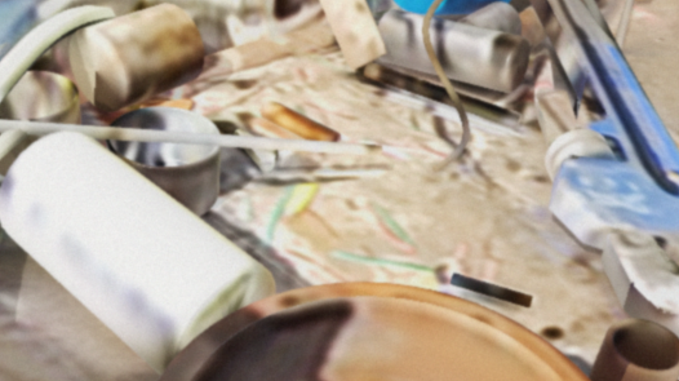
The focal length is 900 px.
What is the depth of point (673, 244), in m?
0.427
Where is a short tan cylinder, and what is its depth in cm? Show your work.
Position in the image: (162, 32)
Edge pixels: (74, 77), (199, 36)
Size in the image = √((199 - 74)² + (77 - 36)²) = 132 px
True size ≈ 7.6 cm
Distance = focal length × true size / size in the image = 900 × 7.6 / 132 = 51.8 cm
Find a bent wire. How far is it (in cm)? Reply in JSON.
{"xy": [435, 5], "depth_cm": 51.2}
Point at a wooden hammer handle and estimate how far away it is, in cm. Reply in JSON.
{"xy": [362, 35], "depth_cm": 53.6}
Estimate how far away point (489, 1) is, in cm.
61.5
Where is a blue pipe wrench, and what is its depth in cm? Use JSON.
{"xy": [607, 178], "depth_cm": 45.5}
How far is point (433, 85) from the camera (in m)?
0.544
